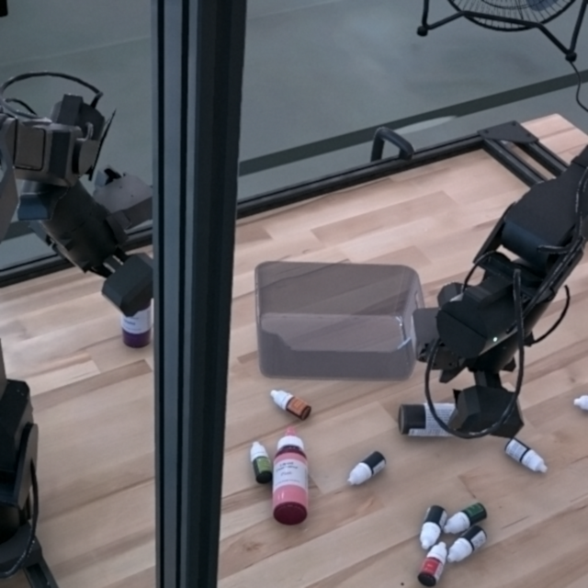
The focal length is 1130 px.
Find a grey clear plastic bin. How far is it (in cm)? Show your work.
Location: (332, 306)
Edges: (338, 380), (340, 262)
Size in the image = sqrt((340 - 338)^2 + (380 - 262)^2) = 118 px
True size: about 14.5 cm
Depth = focal length * true size / size in the image = 1130 * 14.5 / 118 = 138.9 cm
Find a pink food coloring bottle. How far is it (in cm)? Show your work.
Location: (296, 493)
Edges: (290, 445), (290, 525)
Size in the image = 525 - 445 = 80 px
True size: about 8.4 cm
Depth = focal length * true size / size in the image = 1130 * 8.4 / 80 = 118.7 cm
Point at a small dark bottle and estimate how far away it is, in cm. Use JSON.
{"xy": [436, 515], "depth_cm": 114.4}
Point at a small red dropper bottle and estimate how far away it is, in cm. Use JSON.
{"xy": [435, 565], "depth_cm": 109.7}
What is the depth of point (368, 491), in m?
1.19
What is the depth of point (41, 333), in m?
1.33
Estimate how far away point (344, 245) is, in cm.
150.6
